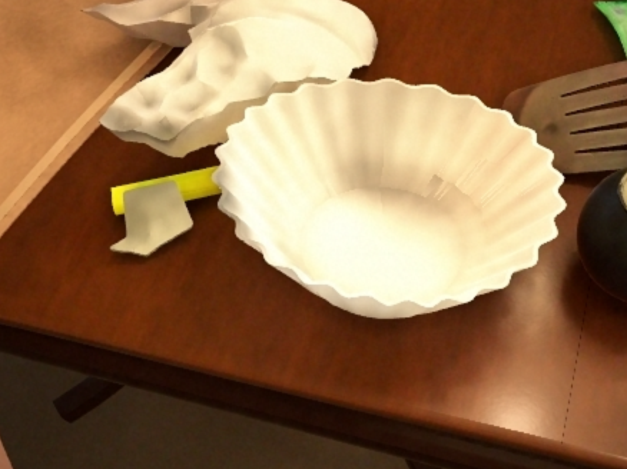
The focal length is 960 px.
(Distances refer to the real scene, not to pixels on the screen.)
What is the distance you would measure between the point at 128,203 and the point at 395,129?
144 mm

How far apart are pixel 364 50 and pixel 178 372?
222 millimetres

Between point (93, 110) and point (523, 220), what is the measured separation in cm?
25.2

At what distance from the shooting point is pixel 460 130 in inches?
19.47

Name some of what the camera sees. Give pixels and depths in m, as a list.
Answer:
- slotted turner (540, 103): 0.528 m

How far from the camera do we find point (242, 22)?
47.8 centimetres

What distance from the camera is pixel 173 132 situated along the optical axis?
46.6 cm

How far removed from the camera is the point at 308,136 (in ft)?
1.619

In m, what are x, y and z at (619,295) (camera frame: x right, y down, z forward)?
(0.143, 0.028, 0.447)

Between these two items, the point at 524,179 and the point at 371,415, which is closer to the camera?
the point at 371,415

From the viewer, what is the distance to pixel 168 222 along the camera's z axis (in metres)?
0.491

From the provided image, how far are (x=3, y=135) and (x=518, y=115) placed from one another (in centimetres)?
28.8

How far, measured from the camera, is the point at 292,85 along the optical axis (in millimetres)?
515

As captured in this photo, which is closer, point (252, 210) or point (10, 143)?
point (252, 210)

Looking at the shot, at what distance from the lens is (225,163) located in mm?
451

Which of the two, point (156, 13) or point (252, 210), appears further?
point (156, 13)

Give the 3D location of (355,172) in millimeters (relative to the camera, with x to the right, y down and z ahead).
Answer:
(22, -33, 508)

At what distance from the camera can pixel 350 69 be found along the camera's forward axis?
0.527m
